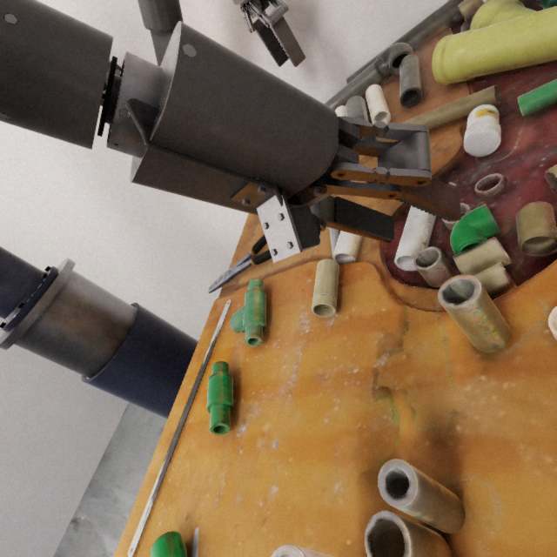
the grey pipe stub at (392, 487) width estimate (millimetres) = 21
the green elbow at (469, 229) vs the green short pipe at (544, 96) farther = green short pipe
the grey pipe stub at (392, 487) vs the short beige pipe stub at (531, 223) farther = short beige pipe stub
